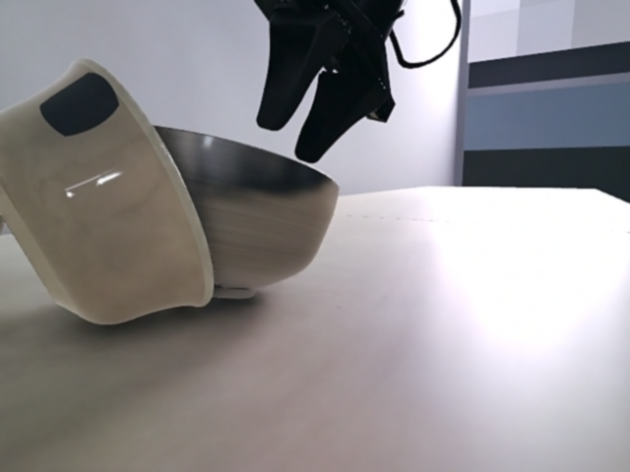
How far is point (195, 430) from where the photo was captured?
110 millimetres

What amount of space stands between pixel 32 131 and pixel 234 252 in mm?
83

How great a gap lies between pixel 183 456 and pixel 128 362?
0.063 m

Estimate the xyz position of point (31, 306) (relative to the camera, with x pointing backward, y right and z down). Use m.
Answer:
(-0.212, -0.152, 0.038)

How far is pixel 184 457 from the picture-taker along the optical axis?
0.326ft

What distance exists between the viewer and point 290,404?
4.81 inches

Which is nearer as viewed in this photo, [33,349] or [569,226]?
[33,349]

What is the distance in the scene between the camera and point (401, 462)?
9.8 centimetres

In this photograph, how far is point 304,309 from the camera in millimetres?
207

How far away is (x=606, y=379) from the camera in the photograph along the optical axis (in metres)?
0.137

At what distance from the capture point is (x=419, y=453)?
10.1 cm

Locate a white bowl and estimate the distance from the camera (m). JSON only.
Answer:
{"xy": [123, 193], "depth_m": 0.142}

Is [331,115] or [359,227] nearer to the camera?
[331,115]

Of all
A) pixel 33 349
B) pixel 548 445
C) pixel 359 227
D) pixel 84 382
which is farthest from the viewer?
pixel 359 227

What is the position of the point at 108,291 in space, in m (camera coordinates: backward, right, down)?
(-0.151, -0.079, 0.021)

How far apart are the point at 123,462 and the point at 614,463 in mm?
121

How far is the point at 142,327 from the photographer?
0.183 metres

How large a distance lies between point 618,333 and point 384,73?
0.215 meters
